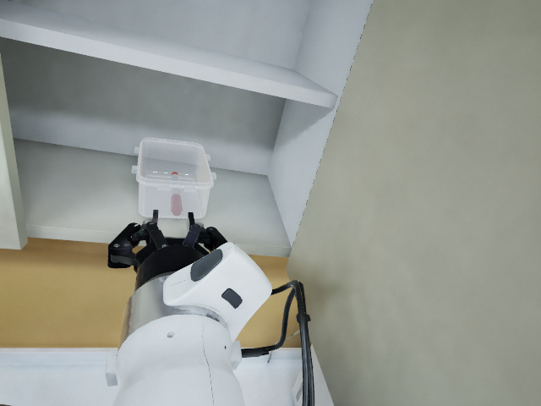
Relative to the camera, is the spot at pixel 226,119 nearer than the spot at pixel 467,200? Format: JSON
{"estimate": false}

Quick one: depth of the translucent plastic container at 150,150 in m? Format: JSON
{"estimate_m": 0.628}

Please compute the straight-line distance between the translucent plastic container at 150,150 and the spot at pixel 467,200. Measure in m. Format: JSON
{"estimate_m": 0.566}

